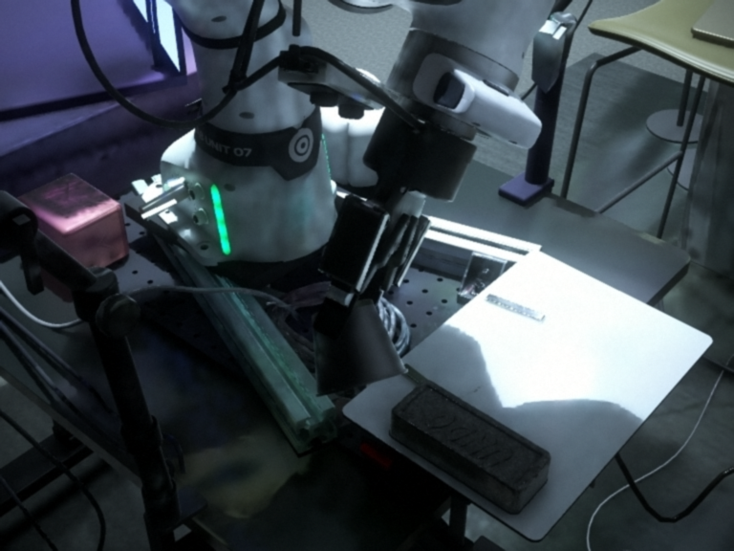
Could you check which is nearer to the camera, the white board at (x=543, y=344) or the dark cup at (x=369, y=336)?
The dark cup

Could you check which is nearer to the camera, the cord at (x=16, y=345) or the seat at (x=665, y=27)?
The cord

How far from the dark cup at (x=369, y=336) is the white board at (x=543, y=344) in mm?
242 mm

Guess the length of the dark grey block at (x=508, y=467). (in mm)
131 mm

